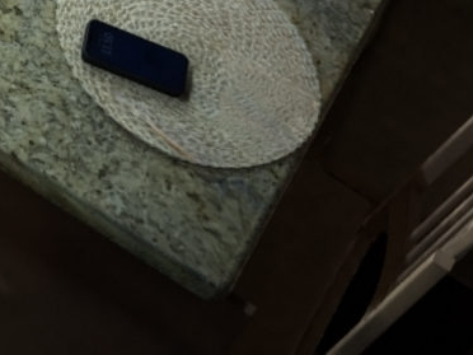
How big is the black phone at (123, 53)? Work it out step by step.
True size: about 14.6 cm
Endpoints: (84, 38), (186, 79)
Apparent size = sqrt((186 - 84)^2 + (79 - 38)^2) = 110 px
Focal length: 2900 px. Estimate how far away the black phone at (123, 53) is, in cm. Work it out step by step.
Distance = focal length * true size / apparent size = 2900 * 14.6 / 110 = 384.9 cm
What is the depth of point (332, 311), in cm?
408.7
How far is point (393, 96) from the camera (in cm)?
439.9
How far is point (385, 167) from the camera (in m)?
4.29
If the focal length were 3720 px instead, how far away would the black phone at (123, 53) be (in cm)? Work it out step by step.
Distance = focal length * true size / apparent size = 3720 * 14.6 / 110 = 493.7 cm
